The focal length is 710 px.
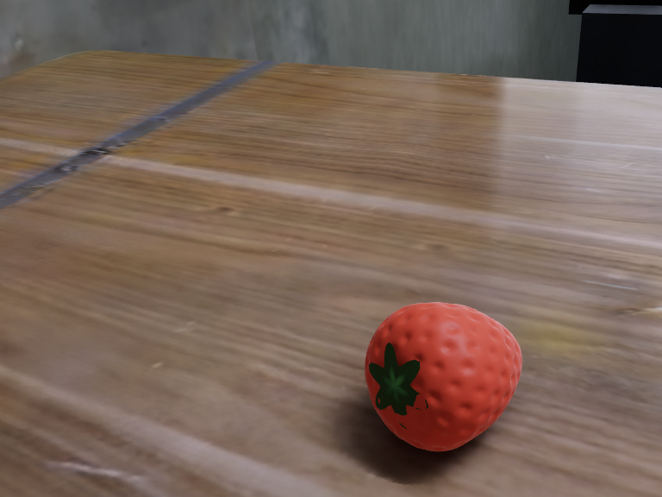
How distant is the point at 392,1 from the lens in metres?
1.318

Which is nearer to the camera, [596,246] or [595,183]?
[596,246]

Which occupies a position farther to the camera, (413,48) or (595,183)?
(413,48)

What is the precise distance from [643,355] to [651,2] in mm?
562

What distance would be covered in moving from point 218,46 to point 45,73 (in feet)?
0.992

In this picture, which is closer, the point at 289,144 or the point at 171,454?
the point at 171,454

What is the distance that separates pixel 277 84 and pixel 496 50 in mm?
1520

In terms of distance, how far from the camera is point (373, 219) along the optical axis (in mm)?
338

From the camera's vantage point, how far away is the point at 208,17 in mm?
870

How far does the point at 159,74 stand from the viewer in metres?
0.599

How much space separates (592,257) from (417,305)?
0.124 meters

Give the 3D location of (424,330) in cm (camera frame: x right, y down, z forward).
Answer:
(2.5, 2.2, 19.2)

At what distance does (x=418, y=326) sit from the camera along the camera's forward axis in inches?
7.60

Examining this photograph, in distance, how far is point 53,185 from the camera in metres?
0.406

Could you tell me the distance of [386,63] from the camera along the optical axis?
133.4 centimetres

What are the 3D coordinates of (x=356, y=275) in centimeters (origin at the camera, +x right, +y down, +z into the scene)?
(1.1, 1.1, 29.5)

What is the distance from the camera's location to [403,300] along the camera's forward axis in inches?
10.89
